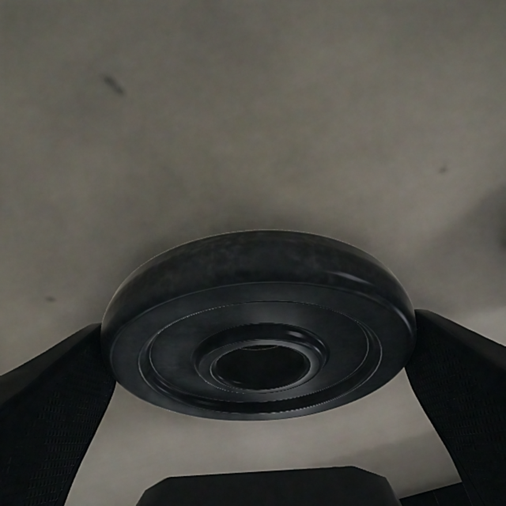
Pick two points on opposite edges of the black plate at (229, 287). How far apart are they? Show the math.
Actual size: about 8.0 cm
Edges: (100, 330), (415, 319)
Apparent size = sqrt((415 - 100)^2 + (330 - 319)^2) = 315 px
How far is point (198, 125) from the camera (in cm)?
10.8
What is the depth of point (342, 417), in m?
0.17
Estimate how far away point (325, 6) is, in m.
0.10
